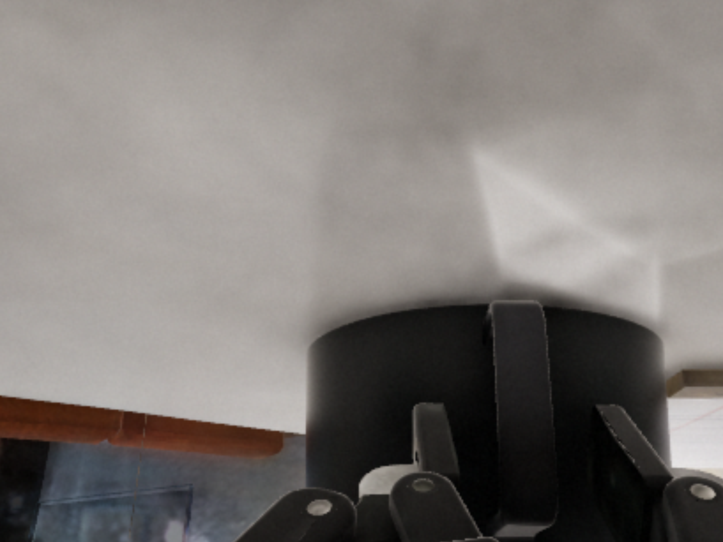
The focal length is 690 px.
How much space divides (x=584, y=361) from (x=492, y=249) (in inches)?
2.01

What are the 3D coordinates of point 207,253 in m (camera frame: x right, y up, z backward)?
(-0.037, 0.004, -0.167)

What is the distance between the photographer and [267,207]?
0.143 m

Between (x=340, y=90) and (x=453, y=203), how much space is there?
4.4 cm

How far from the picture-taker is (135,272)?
0.180 metres

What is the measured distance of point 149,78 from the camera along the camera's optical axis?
10.4cm

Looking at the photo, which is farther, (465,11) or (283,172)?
(283,172)

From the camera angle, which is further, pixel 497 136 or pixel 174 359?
pixel 174 359

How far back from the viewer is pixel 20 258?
0.563 feet

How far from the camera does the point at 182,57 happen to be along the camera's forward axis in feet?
0.325

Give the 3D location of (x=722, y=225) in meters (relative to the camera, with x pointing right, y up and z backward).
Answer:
(0.078, 0.010, -0.145)

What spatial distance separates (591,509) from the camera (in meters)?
0.177

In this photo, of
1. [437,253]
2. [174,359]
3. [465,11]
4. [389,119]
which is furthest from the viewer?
[174,359]

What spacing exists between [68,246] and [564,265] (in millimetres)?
120

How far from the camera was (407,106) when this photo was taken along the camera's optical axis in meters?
0.109

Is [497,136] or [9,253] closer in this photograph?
[497,136]

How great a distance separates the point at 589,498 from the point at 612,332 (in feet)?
0.157

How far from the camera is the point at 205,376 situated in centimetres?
29.2

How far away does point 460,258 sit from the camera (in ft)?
0.551

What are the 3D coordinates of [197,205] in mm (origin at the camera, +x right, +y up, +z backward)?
(-34, 13, -143)

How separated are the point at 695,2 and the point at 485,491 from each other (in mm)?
128

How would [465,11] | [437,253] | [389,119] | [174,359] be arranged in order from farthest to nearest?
[174,359], [437,253], [389,119], [465,11]

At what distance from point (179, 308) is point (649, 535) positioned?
0.140 metres
